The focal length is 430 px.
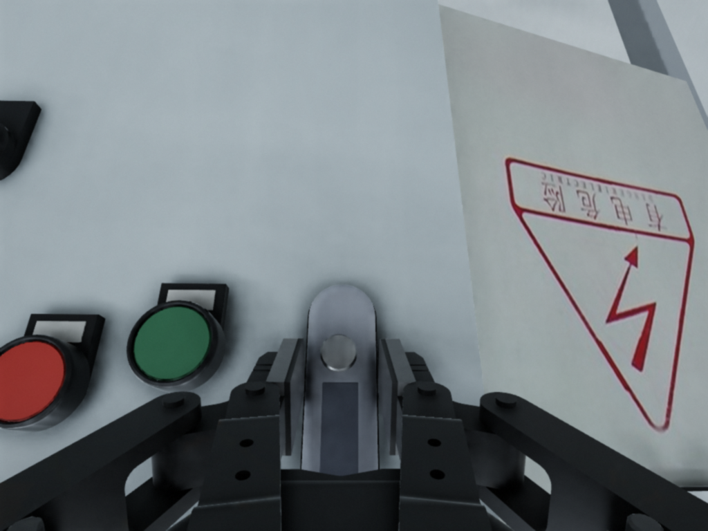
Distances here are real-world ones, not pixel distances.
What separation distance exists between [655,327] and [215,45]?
32.7 centimetres

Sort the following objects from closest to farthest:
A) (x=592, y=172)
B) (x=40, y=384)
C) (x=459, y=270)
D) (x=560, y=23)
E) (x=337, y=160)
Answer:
(x=40, y=384)
(x=459, y=270)
(x=337, y=160)
(x=592, y=172)
(x=560, y=23)

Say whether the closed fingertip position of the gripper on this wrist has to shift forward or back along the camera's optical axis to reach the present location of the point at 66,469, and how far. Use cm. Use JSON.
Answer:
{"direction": "back", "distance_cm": 7.0}

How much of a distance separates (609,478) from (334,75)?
0.208 metres

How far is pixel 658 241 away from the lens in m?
0.332

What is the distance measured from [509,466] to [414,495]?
0.046 m

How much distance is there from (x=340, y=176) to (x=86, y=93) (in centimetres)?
13.5

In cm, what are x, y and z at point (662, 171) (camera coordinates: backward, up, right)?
(-37.0, 8.0, 26.3)

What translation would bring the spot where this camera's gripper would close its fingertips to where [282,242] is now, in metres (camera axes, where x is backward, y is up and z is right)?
(-0.035, 0.046, -0.026)

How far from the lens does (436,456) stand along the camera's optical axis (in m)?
0.076

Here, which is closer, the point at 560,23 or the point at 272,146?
the point at 272,146

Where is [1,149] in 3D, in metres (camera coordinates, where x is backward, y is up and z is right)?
(-0.188, 0.050, -0.153)

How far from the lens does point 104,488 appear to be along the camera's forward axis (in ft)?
0.265

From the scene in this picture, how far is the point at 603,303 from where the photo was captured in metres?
0.290

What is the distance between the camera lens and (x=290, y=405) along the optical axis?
11.9 centimetres

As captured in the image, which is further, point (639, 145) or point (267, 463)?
point (639, 145)

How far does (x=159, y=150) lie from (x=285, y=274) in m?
0.089

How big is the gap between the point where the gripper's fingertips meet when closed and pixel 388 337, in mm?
28

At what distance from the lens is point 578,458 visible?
0.084 meters

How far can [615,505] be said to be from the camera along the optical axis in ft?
0.246

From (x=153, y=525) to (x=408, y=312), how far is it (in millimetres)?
109

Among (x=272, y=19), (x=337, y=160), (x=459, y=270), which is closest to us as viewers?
(x=459, y=270)

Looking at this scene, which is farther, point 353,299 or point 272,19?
point 272,19

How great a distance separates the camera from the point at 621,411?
0.260 meters

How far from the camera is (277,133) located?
209 millimetres

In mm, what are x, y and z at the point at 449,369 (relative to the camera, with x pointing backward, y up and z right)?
(-164, -39, 36)

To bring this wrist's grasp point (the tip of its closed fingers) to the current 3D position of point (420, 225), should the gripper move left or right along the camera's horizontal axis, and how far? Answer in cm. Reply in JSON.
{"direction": "right", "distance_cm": 3.3}
